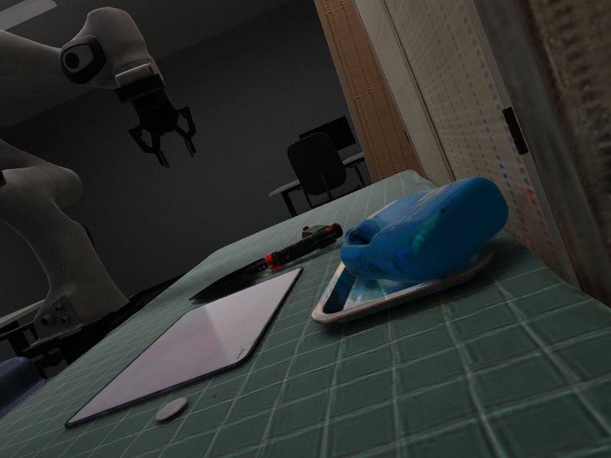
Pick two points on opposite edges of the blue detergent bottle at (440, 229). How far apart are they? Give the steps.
Actual size: about 18.9 cm
Edge pixels: (343, 263), (507, 207)
Size in pixels = sqrt((507 - 343)^2 + (263 - 207)^2) = 173 px
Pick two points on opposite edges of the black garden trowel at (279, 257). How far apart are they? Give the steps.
Actual size: about 31.2 cm
Edge pixels: (190, 300), (342, 228)
Size in pixels = sqrt((342 - 190)^2 + (300 - 228)^2) = 168 px
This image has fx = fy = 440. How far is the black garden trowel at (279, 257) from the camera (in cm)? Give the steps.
Distance = focal length * actual size / size in pixels = 440 * 31.2 / 168 = 81.7 cm
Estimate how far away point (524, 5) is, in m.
0.34
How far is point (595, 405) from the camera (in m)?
0.21
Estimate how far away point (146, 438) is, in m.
0.38
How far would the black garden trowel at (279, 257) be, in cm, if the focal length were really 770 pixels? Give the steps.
Distance = focal length * actual size / size in pixels = 770 * 31.2 / 168 = 143.0 cm
